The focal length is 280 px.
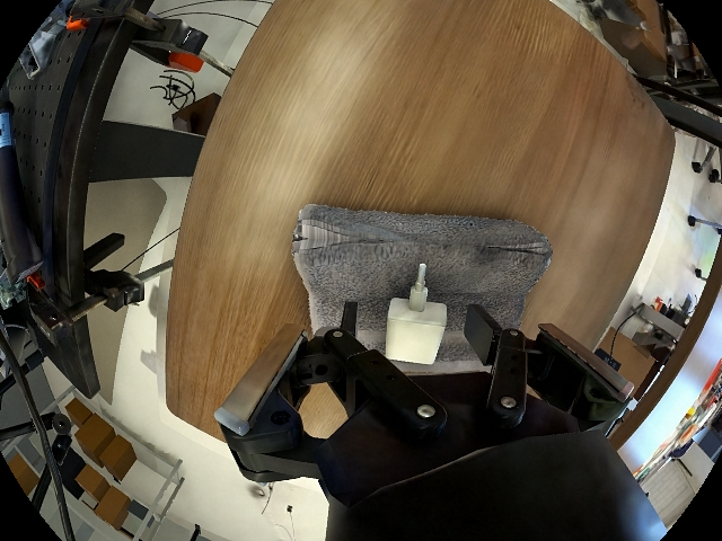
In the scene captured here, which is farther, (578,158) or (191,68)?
(191,68)

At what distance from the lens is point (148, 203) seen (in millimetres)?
908

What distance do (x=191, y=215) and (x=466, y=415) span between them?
0.244 metres

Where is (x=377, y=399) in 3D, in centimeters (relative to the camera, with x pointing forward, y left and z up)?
(7.9, -0.5, -3.9)

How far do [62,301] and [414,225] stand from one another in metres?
0.346

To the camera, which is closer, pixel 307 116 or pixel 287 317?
pixel 307 116

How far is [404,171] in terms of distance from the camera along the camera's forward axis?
0.193 m

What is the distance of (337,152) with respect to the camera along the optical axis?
0.627ft

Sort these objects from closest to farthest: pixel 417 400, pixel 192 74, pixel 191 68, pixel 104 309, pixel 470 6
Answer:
pixel 417 400, pixel 470 6, pixel 191 68, pixel 192 74, pixel 104 309

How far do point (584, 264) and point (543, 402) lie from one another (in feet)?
0.688

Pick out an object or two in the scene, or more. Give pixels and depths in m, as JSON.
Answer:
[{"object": "white charger", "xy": [422, 324], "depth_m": 0.166}]

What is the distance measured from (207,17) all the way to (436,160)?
1.266m

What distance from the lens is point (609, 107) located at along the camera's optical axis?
0.519ft

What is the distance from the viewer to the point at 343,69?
0.171m

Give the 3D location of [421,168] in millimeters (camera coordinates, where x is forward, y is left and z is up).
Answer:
(192, -44, 75)

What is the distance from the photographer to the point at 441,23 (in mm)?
153

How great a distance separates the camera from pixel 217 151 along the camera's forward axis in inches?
7.55

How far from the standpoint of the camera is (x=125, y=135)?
0.226 meters
